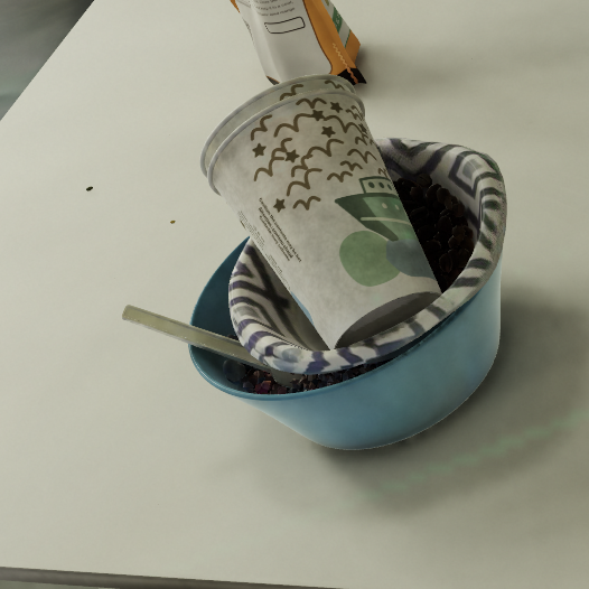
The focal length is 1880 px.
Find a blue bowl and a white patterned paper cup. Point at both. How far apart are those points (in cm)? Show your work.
Blue bowl: pixel (323, 417), depth ~ 92.1 cm
White patterned paper cup: pixel (337, 200), depth ~ 90.2 cm
Difference in the image plane ~ 10.6 cm
Depth difference = 92.1 - 90.2 = 1.9 cm
Straight-line distance = sqrt(difference in the image plane**2 + depth difference**2) = sqrt(10.6**2 + 1.9**2) = 10.8 cm
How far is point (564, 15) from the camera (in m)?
1.194
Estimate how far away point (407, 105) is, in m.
1.204
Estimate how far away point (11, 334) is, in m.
1.226
